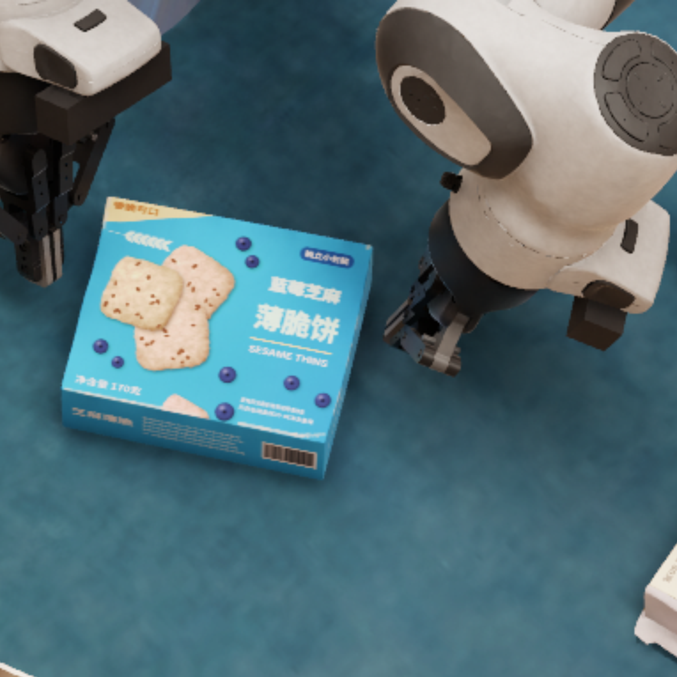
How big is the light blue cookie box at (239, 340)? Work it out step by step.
Physical span ≈ 16.9 cm
Edges: (81, 308), (352, 364)
Span in the image = sqrt((352 - 81)^2 + (364 - 308)^2) = 277 px
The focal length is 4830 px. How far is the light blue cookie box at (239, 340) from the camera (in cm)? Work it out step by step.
Depth = focal length * physical span / span in the image = 4830 * 16.9 / 277 = 294.7 cm
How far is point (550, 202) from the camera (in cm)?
268.7
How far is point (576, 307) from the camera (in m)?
2.805
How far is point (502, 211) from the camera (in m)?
2.723
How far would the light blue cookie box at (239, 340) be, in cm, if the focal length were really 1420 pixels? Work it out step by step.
Depth = focal length * physical span / span in the image = 1420 * 16.9 / 277 = 86.6 cm
